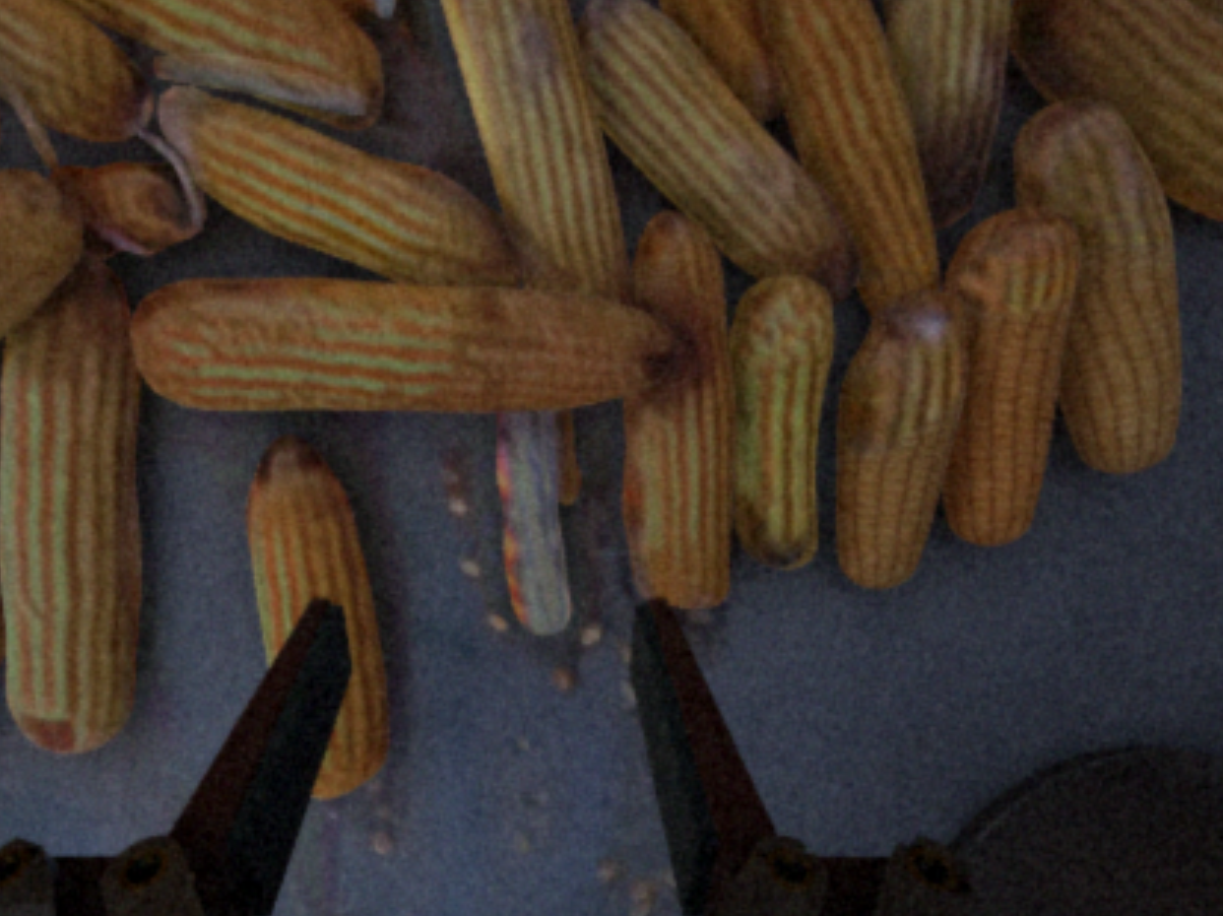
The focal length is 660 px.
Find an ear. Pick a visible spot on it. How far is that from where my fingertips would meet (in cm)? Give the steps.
Where the fingertips would meet: pixel (491, 619), depth ≈ 15.9 cm
Ear: pixel (1100, 155), depth ≈ 28.4 cm
Forward = object depth − fingertip depth = 28.4 − 15.9 = 12.5 cm
Right of the fingertips ≈ 25.7 cm
Down from the fingertips ≈ -17.9 cm
Total distance = √(forward² + right² + down²) = √(12.5² + 25.7² + (-17.9)²) = 33.7 cm
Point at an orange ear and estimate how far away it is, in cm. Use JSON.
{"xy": [861, 163], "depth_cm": 28.4}
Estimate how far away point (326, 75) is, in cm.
26.4
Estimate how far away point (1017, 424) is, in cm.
28.6
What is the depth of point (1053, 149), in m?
0.292
